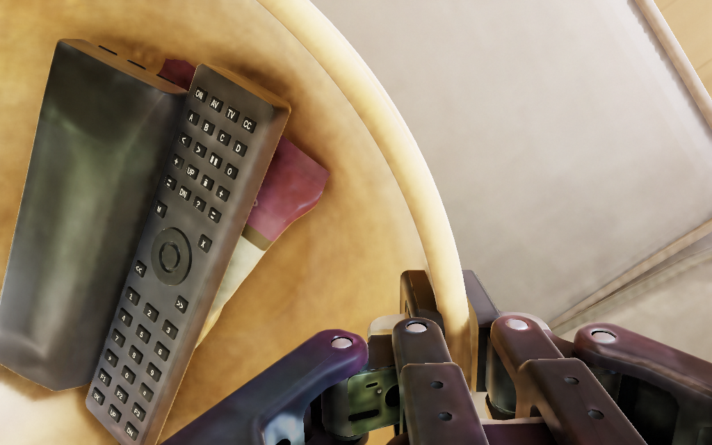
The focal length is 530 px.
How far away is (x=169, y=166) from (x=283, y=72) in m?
0.06

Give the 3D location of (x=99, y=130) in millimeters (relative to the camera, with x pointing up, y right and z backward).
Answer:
(36, -100, -206)

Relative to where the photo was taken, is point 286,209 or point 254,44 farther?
point 286,209

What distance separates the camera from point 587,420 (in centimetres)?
8.7

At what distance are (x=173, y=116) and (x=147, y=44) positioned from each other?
0.128 feet

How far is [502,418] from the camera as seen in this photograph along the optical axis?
12.8 cm

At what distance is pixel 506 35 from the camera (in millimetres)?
235

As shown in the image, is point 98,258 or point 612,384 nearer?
point 612,384

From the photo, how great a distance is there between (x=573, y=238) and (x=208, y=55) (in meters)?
0.20

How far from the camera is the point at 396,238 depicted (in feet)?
0.68

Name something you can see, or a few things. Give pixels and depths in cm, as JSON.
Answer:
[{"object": "black rectangular box", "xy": [60, 313], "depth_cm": 23.6}, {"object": "remote", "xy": [153, 306], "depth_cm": 23.8}]

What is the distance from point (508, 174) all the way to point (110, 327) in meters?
0.20

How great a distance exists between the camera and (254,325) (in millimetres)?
288

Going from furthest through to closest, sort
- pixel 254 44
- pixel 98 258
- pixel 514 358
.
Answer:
pixel 98 258, pixel 254 44, pixel 514 358

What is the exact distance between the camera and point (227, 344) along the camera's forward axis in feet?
0.96

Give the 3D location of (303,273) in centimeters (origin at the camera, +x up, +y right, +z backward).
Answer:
(-2.6, -2.7, -27.3)

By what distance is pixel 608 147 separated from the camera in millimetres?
251

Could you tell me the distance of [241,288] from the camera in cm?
28.3
